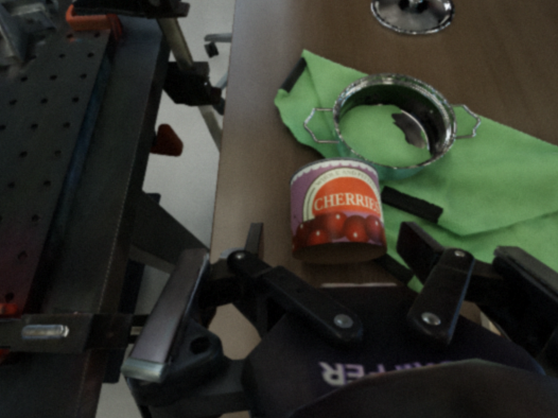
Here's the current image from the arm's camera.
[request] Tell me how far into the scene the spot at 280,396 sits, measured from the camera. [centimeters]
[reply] 5.8 cm
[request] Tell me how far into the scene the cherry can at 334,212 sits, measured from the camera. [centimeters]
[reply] 15.2 cm
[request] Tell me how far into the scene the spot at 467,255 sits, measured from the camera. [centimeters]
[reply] 11.1 cm
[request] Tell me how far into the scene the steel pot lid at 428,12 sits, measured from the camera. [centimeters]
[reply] 31.9 cm
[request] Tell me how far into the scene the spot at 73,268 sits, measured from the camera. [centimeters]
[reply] 16.8 cm
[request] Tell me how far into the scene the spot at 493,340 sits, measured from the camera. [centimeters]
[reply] 7.2 cm
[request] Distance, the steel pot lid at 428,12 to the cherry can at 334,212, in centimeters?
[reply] 32.3 cm
